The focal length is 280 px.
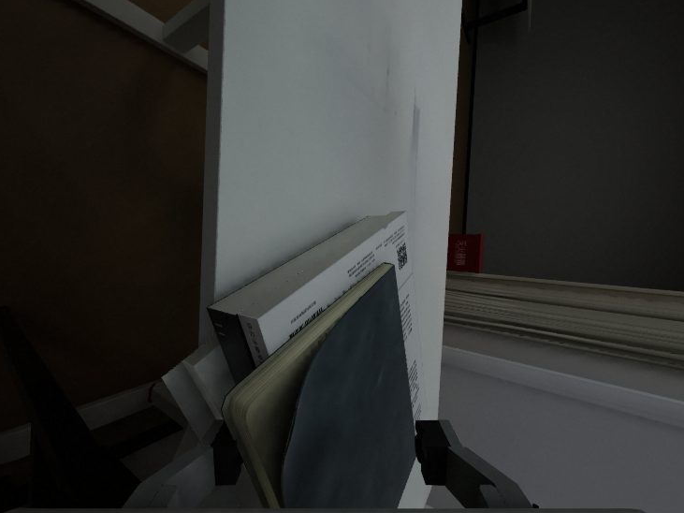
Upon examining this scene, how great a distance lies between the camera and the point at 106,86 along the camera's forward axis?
2.145 ft

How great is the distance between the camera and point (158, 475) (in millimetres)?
99

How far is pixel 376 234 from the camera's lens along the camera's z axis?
0.21m

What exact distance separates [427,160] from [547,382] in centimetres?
154.2

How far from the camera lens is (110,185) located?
2.218ft

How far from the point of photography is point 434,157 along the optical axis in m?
0.50

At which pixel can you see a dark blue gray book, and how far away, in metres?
(328, 447), 0.150 metres

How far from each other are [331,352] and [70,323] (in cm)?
78.8

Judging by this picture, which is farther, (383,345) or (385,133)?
(385,133)

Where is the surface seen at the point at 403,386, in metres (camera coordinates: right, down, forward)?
(0.053, 0.112, 0.243)

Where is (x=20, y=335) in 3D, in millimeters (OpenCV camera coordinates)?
(-495, 121, 428)

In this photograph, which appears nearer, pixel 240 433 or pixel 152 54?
pixel 240 433

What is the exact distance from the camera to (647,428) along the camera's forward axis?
3.797 feet

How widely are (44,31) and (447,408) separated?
1666 millimetres

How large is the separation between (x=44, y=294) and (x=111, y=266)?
0.421 feet

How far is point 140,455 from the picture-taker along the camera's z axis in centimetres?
70.9

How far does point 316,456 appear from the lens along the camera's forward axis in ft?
0.46
